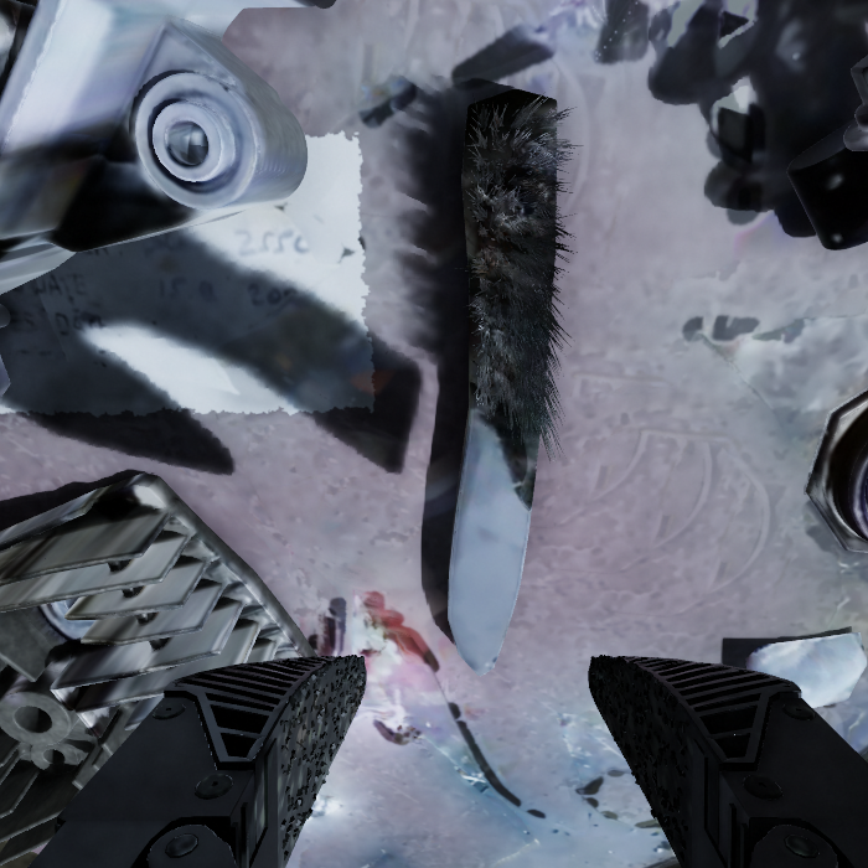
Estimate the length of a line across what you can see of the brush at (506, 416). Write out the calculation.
Real span: about 20.1 cm
Edge pixels: (493, 668), (525, 90)
Span in the image = sqrt((525 - 493)^2 + (668 - 90)^2) = 579 px
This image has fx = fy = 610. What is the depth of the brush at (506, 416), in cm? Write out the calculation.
Depth = focal length * real span / span in the image = 610 * 20.1 / 579 = 21.2 cm
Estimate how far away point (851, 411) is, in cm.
21.5
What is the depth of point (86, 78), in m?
0.124
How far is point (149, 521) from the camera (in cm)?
21.5
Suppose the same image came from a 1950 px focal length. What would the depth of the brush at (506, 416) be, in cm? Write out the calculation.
Depth = focal length * real span / span in the image = 1950 * 20.1 / 579 = 67.7 cm
